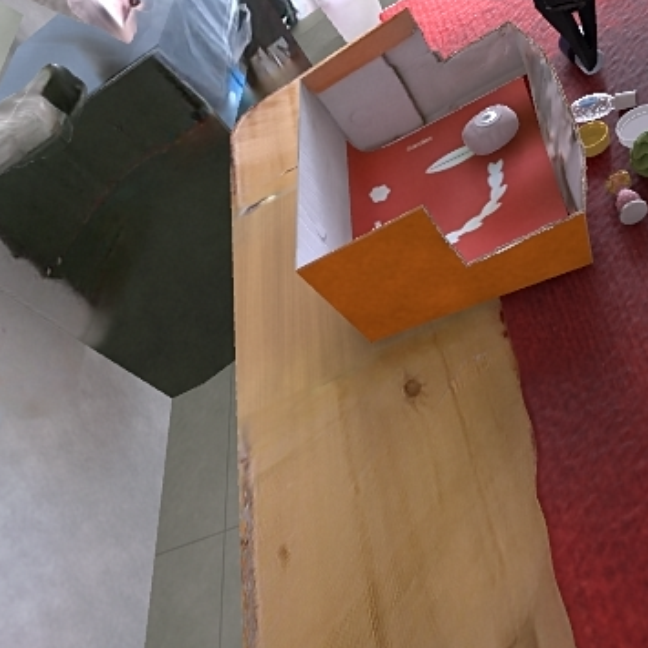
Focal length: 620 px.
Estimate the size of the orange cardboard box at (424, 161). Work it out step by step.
Real size: about 25.9 cm
Endpoints: (296, 208), (571, 109)
Apparent size = sqrt((571 - 296)^2 + (208 - 109)^2) = 292 px
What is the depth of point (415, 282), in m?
0.52
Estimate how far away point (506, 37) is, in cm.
63.2
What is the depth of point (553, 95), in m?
0.57
